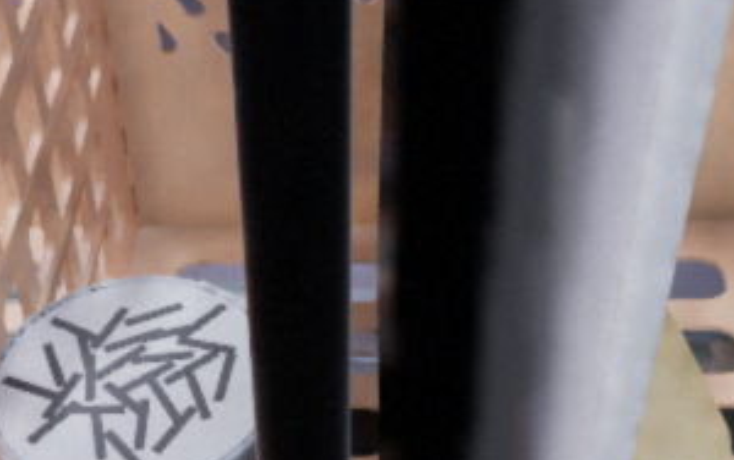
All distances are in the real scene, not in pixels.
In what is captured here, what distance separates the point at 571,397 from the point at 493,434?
0.070ft

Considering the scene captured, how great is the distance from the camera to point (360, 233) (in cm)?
34.9

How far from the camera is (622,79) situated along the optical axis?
0.104 ft

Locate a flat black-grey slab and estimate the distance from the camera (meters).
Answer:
(539, 118), 0.046 meters

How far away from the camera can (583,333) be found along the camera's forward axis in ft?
0.120

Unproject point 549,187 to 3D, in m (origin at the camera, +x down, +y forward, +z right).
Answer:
(-0.001, 0.043, 0.006)

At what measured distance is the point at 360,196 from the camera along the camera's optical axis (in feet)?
1.136

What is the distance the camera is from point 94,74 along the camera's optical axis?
307mm

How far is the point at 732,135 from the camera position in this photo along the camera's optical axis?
333 millimetres

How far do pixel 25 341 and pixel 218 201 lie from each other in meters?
0.129

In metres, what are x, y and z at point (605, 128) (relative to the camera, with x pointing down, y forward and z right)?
(-0.002, 0.034, 0.006)

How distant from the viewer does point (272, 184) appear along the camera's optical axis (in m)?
0.035

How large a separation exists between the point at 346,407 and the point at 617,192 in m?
0.013

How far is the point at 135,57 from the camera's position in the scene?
32.0 centimetres

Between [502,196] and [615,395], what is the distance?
24mm
